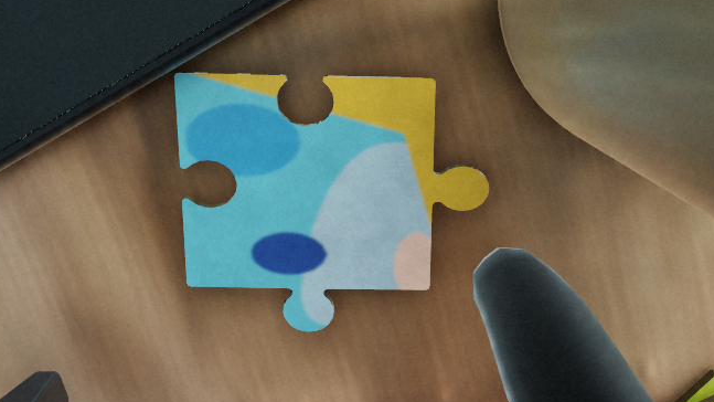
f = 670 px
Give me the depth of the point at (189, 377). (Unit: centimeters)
16.9 cm.
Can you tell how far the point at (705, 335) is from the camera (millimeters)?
168 mm.
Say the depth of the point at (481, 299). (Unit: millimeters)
84 mm.
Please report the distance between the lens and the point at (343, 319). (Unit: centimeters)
16.5 cm.
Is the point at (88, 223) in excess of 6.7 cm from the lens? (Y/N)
Y.
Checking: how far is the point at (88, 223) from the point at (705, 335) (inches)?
6.0 in.
